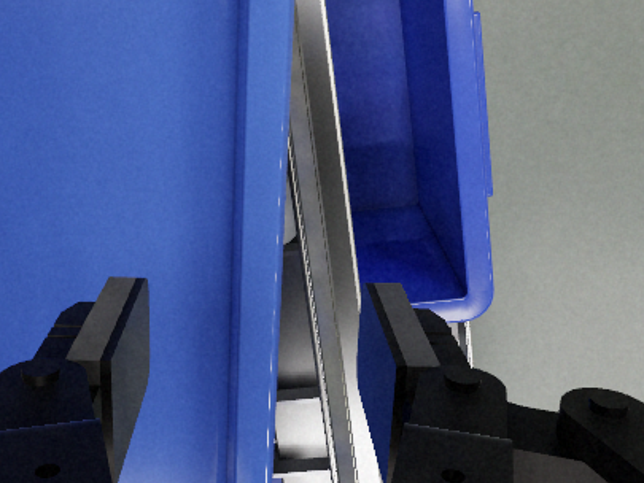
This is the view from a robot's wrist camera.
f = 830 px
3D dist the spot at pixel (638,453) to the spot at pixel (112,78) ... 22.5 cm
extra depth of the spot at pixel (578,288) over the spot at pixel (638,453) ... 94.2 cm
spatial distance the spot at pixel (99,102) to the spot at pixel (562,321) ... 87.7 cm
3D distance between the spot at pixel (622,431) and the spot at pixel (578,288) ... 97.9 cm
